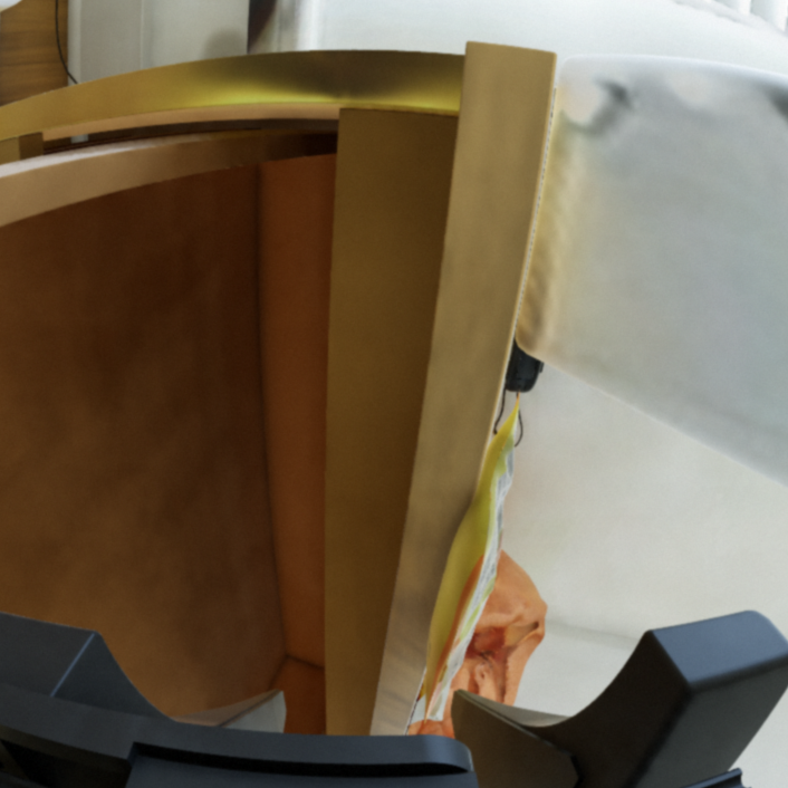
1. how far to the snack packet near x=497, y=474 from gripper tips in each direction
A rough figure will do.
Right by 5 centimetres, up by 5 centimetres, forward by 5 centimetres
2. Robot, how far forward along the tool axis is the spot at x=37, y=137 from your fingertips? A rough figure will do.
12 centimetres
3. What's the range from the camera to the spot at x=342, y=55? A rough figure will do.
12 centimetres
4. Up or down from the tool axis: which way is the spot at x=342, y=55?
Up
